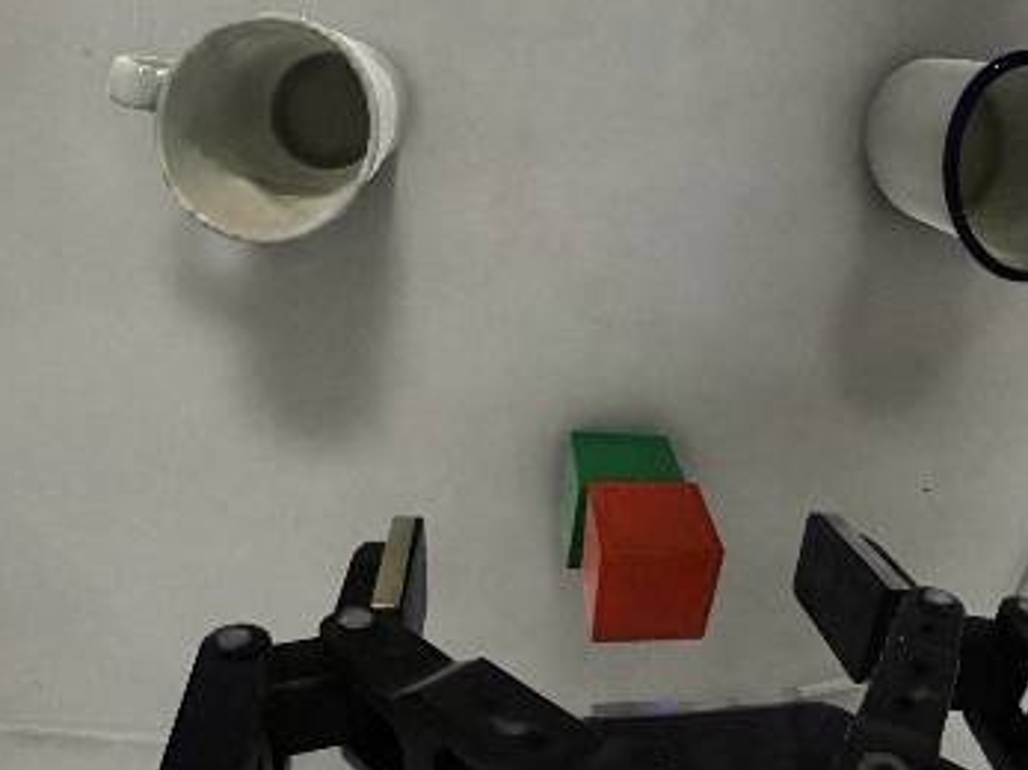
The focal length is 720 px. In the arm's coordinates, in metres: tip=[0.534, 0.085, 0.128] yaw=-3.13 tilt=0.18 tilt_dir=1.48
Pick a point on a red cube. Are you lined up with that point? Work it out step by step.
Red cube: at (656, 537)
Spot straight below the gripper: (559, 293)
Offset right in the image ~ 0.035 m
Offset up in the image ~ -0.068 m
Image right, in the arm's axes = (cos(yaw), sin(yaw)) = (cos(-3.13), sin(-3.13)) = (-1.000, -0.012)
Image up, in the arm's axes = (-sin(yaw), cos(yaw)) = (0.012, -1.000)
Move = offset right * image right + offset up * image up = 0.035 * (-1.000, -0.012) + (-0.068) * (0.012, -1.000) = (-0.036, 0.068) m
Target = tip + move = (0.534, 0.085) + (-0.036, 0.068) = (0.498, 0.153) m
Distance to move = sqrt((-0.036)**2 + 0.068**2) = 0.077 m
Lined up (within 0.02 m)? 0.077 >= 0.02, so no
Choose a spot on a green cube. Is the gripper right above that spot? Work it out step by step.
Green cube: at (623, 466)
Spot straight below the gripper: (559, 293)
Offset right in the image ~ 0.031 m
Offset up in the image ~ -0.071 m
Image right, in the arm's axes = (cos(yaw), sin(yaw)) = (cos(-3.13), sin(-3.13)) = (-1.000, -0.012)
Image up, in the arm's axes = (-sin(yaw), cos(yaw)) = (0.012, -1.000)
Move = offset right * image right + offset up * image up = 0.031 * (-1.000, -0.012) + (-0.071) * (0.012, -1.000) = (-0.032, 0.071) m
Target = tip + move = (0.534, 0.085) + (-0.032, 0.071) = (0.502, 0.156) m
Distance to move = sqrt((-0.032)**2 + 0.071**2) = 0.078 m
Lined up (within 0.02 m)? 0.078 >= 0.02, so no
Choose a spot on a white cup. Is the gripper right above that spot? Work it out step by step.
White cup: at (937, 152)
Spot straight below the gripper: (559, 293)
Offset right in the image ~ 0.137 m
Offset up in the image ~ 0.087 m
Image right, in the arm's axes = (cos(yaw), sin(yaw)) = (cos(-3.13), sin(-3.13)) = (-1.000, -0.012)
Image up, in the arm's axes = (-sin(yaw), cos(yaw)) = (0.012, -1.000)
Move = offset right * image right + offset up * image up = 0.137 * (-1.000, -0.012) + 0.087 * (0.012, -1.000) = (-0.136, -0.089) m
Target = tip + move = (0.534, 0.085) + (-0.136, -0.089) = (0.398, -0.004) m
Distance to move = sqrt((-0.136)**2 + (-0.089)**2) = 0.163 m
Lined up (within 0.02 m)? 0.163 >= 0.02, so no
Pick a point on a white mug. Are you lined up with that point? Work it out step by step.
White mug: at (247, 102)
Spot straight below the gripper: (559, 293)
Offset right in the image ~ -0.124 m
Offset up in the image ~ 0.090 m
Image right, in the arm's axes = (cos(yaw), sin(yaw)) = (cos(-3.13), sin(-3.13)) = (-1.000, -0.012)
Image up, in the arm's axes = (-sin(yaw), cos(yaw)) = (0.012, -1.000)
Move = offset right * image right + offset up * image up = -0.124 * (-1.000, -0.012) + 0.090 * (0.012, -1.000) = (0.125, -0.089) m
Target = tip + move = (0.534, 0.085) + (0.125, -0.089) = (0.659, -0.004) m
Distance to move = sqrt(0.125**2 + (-0.089)**2) = 0.153 m
Lined up (within 0.02 m)? 0.153 >= 0.02, so no
